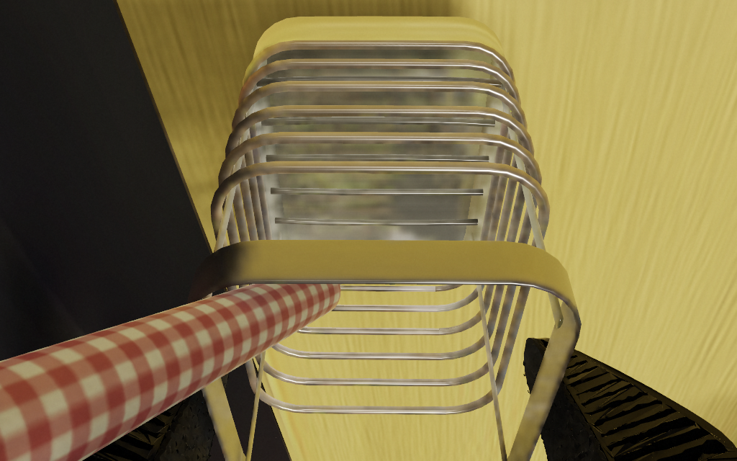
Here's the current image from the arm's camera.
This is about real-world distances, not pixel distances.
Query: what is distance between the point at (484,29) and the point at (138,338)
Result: about 131 mm
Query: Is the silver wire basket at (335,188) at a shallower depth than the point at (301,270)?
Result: no
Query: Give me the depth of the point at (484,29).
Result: about 178 mm
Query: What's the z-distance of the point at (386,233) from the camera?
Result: about 238 mm
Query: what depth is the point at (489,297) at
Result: about 210 mm
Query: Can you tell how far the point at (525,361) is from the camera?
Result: about 168 mm
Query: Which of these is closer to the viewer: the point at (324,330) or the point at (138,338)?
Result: the point at (138,338)
